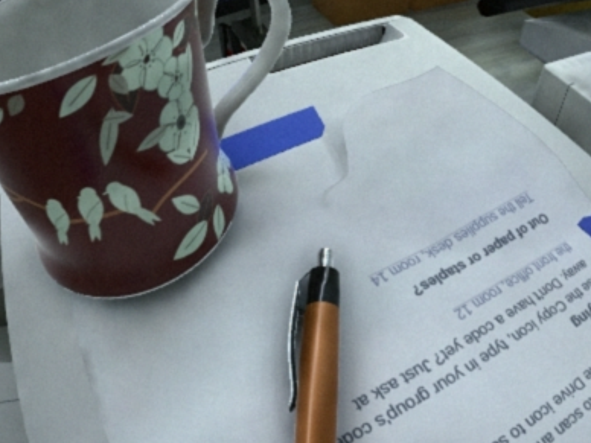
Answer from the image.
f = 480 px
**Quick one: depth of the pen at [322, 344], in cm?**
14.2cm.

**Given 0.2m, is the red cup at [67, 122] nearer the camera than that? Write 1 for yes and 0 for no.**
1

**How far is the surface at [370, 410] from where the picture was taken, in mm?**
Estimated at 140mm.

